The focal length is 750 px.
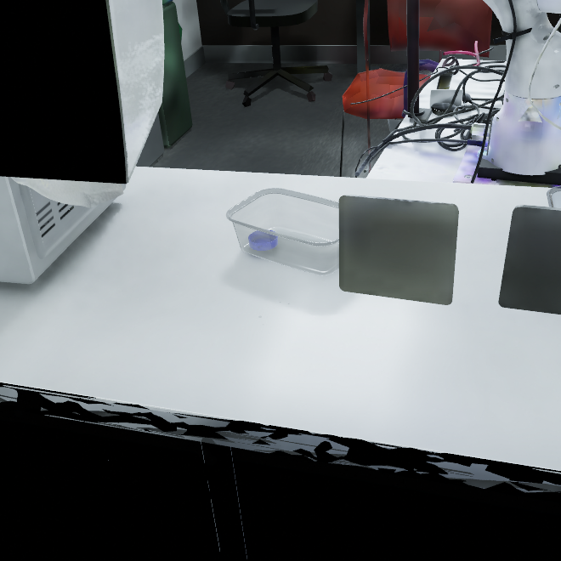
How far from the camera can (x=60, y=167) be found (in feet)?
2.04

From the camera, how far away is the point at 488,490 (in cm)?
67.4

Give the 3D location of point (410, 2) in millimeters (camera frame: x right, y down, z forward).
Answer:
(280, -597, 1632)

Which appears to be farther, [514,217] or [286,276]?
[286,276]

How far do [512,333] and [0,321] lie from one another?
23.48 inches

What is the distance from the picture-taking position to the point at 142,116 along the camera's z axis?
2.067ft

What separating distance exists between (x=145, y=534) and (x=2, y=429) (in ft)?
0.67

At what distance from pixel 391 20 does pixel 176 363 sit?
222.1 cm

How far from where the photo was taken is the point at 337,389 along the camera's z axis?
756 millimetres

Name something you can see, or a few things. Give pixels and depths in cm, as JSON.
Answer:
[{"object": "clear plastic container", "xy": [311, 218], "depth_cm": 102.5}]

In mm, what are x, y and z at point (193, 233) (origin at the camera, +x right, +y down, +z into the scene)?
(-124, -67, 1067)

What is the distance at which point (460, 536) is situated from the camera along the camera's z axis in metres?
0.72

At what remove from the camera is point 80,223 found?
1.04m

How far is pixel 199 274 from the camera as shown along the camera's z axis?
3.173 ft

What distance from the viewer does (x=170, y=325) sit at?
87.3cm

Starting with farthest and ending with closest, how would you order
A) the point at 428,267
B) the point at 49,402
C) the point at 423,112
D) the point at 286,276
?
the point at 423,112, the point at 286,276, the point at 49,402, the point at 428,267

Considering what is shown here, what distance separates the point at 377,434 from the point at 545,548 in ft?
0.60

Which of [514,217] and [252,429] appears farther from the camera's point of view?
[252,429]
